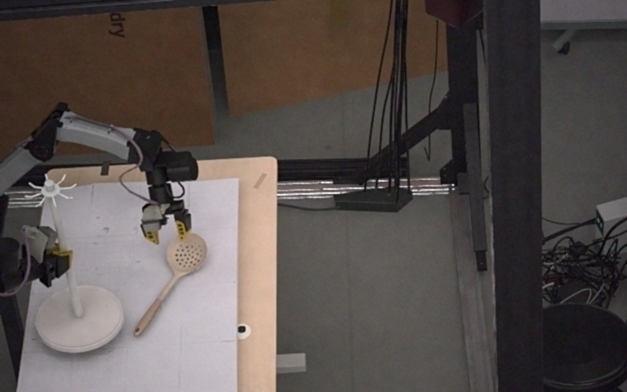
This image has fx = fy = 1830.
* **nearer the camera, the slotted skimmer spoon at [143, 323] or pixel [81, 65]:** slotted skimmer spoon at [143, 323]
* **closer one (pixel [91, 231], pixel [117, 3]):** pixel [117, 3]
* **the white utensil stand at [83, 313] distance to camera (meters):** 4.34
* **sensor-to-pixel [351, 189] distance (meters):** 5.71
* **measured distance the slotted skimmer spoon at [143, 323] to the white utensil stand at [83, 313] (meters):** 0.14
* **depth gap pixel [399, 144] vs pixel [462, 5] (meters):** 2.75
